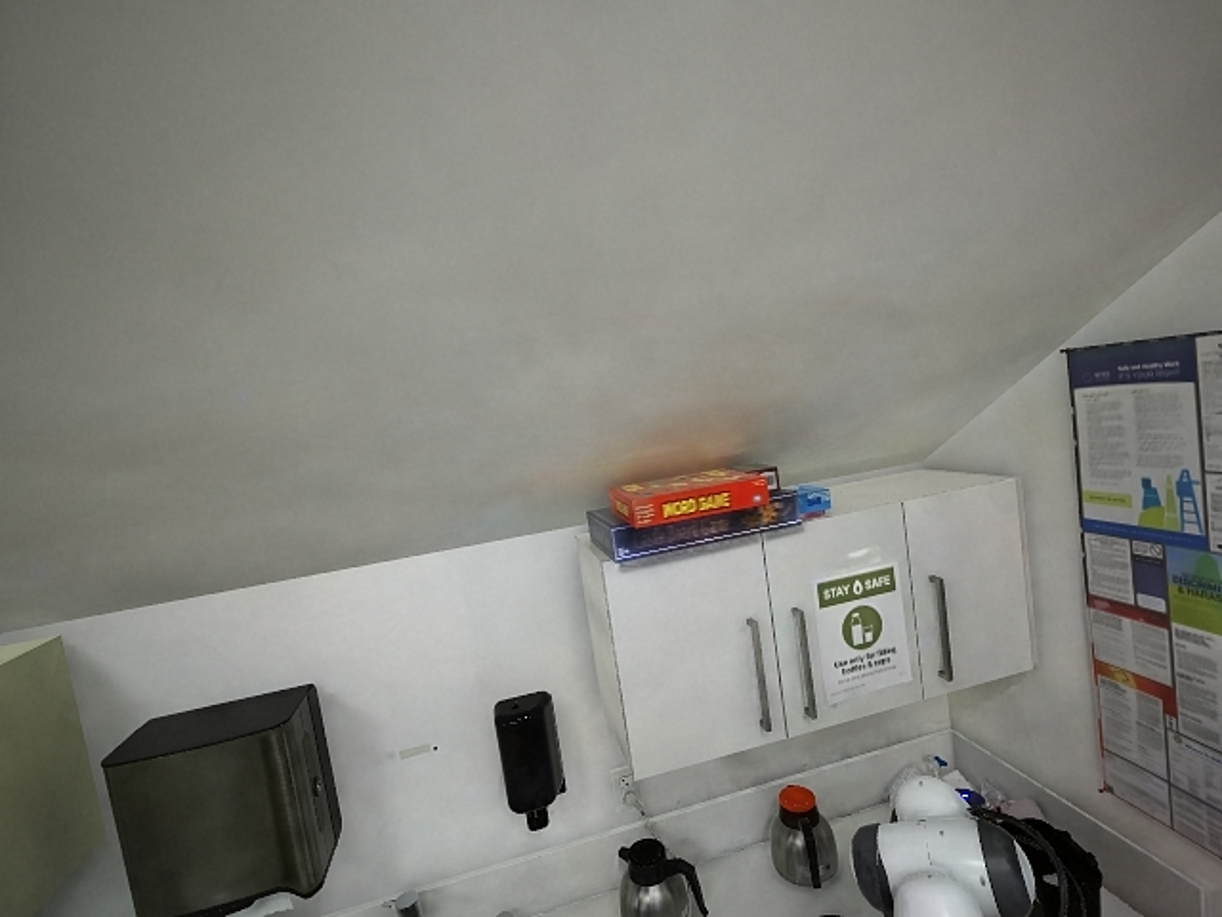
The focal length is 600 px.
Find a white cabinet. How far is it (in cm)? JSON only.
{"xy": [860, 554], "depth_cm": 130.2}
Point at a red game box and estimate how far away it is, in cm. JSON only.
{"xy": [653, 511], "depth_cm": 110.8}
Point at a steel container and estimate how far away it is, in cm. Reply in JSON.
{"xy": [646, 885], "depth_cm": 138.0}
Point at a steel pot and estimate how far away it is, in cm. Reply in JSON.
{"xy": [810, 839], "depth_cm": 141.4}
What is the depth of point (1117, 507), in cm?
119.3
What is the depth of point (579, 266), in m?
0.732
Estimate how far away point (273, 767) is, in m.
1.167
